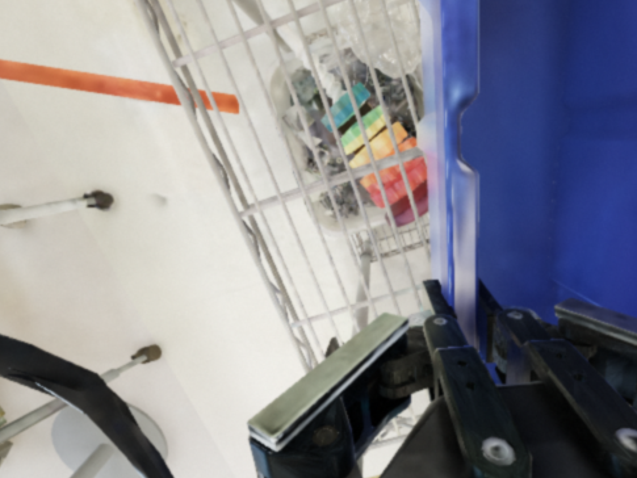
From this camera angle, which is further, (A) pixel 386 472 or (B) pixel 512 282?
(B) pixel 512 282

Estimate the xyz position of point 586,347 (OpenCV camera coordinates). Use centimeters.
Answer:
(8.4, 3.4, 10.0)

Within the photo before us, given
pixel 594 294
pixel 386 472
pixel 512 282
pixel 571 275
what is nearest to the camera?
pixel 386 472

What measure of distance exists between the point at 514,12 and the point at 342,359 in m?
0.241

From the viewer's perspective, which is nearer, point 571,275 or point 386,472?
point 386,472

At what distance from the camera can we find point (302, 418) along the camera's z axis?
0.265 ft

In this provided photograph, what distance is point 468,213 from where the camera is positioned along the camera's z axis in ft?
0.397

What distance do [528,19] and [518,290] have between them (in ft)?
0.616

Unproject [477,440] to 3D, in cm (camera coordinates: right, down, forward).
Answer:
(3.1, 4.0, 6.5)

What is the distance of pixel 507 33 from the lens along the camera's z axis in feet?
0.716

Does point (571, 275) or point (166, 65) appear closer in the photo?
point (571, 275)

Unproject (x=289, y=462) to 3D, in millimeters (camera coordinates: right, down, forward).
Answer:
(-5, 48, 75)

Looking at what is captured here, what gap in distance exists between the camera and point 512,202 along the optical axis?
24.5 centimetres

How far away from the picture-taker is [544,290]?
260 mm

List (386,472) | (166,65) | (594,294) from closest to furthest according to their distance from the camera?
(386,472) < (594,294) < (166,65)

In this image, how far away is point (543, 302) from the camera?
0.263 metres

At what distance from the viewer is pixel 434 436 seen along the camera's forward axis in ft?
0.245

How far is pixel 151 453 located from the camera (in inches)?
3.27

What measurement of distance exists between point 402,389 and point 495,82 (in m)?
0.210

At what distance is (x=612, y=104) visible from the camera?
0.619ft

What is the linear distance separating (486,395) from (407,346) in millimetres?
39

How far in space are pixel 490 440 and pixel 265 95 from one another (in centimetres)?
26.7

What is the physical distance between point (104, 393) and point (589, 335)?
12.3 cm
